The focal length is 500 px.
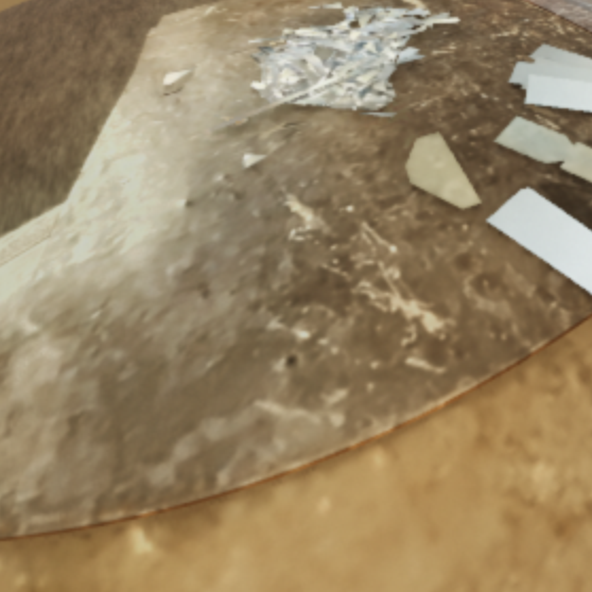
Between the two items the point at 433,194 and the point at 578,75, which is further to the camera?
the point at 578,75

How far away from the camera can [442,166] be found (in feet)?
1.249

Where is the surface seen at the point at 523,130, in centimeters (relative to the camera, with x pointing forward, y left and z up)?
(39.2, -20.2, 13.2)

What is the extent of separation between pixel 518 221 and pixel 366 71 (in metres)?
0.253

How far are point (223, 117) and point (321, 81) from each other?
0.111 meters

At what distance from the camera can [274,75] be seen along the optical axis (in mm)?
501

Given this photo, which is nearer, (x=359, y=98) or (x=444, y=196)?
(x=444, y=196)

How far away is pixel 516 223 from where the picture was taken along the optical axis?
0.333 m

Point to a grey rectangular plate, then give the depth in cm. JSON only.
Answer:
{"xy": [578, 253], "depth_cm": 30.8}

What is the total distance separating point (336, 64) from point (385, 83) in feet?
0.230

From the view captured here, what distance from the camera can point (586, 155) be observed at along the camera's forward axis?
0.360 m

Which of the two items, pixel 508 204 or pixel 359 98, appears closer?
pixel 508 204

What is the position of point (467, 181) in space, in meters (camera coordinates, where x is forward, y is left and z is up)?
(0.366, -0.134, 0.082)

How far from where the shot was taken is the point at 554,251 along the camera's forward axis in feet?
1.026

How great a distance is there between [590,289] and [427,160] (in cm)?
17.1

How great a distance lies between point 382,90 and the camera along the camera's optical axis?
45.0 cm

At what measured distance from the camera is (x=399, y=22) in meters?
0.542

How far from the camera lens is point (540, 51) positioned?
1.535 feet
